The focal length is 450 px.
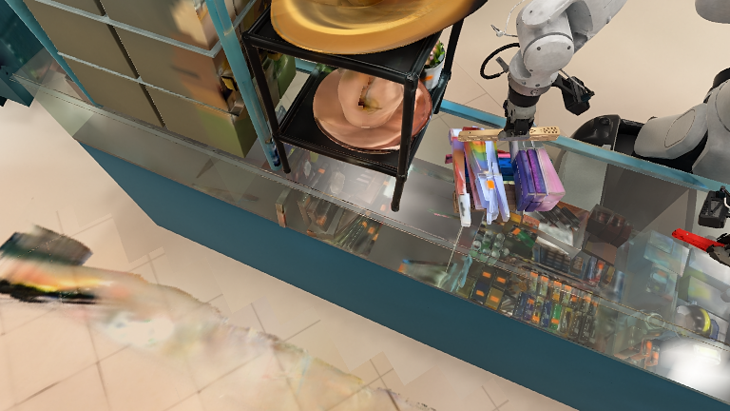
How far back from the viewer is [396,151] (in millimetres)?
918

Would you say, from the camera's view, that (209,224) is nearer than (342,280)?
No

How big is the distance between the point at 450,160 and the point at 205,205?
34.15 inches

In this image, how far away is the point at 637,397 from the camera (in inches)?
49.36

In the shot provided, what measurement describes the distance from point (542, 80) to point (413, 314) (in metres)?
0.958

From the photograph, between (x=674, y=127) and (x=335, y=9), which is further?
(x=674, y=127)

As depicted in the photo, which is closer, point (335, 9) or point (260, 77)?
point (335, 9)

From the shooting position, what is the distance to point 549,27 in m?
0.667

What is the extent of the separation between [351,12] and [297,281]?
1265mm

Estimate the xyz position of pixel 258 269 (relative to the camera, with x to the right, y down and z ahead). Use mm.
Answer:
(-460, 276, 1917)

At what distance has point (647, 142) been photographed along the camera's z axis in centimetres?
151.7

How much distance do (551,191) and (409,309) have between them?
73.3 centimetres

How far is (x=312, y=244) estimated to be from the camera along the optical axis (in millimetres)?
1352

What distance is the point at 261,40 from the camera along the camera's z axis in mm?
715

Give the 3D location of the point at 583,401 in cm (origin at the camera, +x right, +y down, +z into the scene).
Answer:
(73.5, 66.2, 150.4)

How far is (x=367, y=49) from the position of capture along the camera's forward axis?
2.090ft

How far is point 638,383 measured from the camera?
1.170 meters
